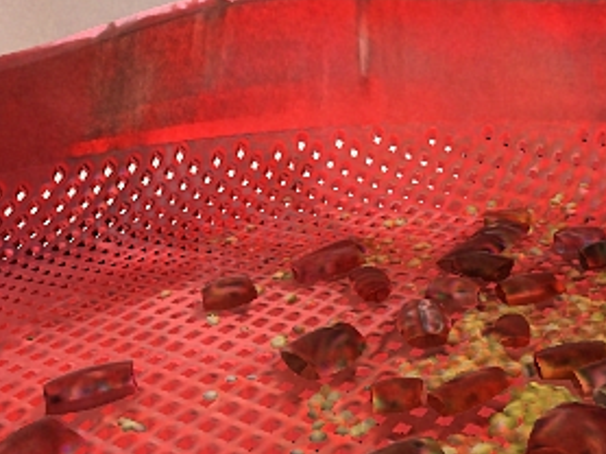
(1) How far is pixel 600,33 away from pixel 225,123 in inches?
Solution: 5.0 inches
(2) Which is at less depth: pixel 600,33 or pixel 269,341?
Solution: pixel 269,341
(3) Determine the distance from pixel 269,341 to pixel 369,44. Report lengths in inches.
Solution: 4.8 inches
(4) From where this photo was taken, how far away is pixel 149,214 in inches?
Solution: 11.7 inches
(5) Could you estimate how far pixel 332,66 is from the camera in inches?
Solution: 11.5 inches
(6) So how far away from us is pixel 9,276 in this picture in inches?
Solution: 10.9 inches
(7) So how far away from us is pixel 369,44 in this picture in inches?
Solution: 11.3 inches
